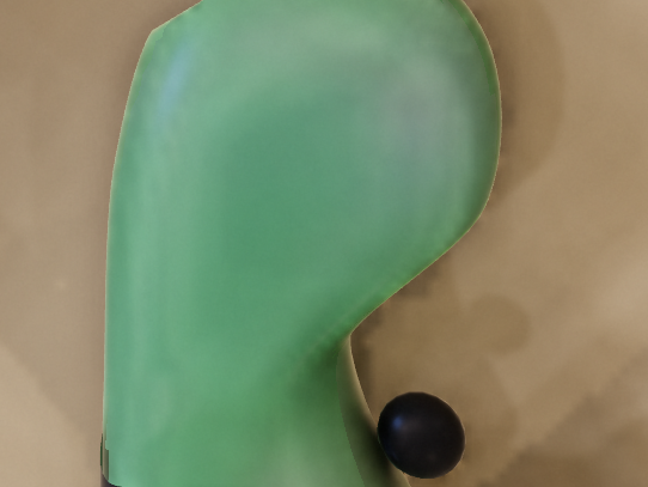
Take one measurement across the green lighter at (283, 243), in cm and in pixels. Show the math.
Physical size ~ 3.2 cm
Edges: (107, 223), (435, 261)
Size in pixels = sqrt((435 - 107)**2 + (261 - 223)**2) = 330 px
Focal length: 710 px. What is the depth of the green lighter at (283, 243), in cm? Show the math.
Depth = focal length * physical size / size in pixels = 710 * 3.2 / 330 = 6.9 cm
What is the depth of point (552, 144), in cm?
10.0
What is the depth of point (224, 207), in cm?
6.6
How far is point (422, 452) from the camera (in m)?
0.080
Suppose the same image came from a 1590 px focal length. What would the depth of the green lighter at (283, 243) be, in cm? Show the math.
Depth = focal length * physical size / size in pixels = 1590 * 3.2 / 330 = 15.4 cm
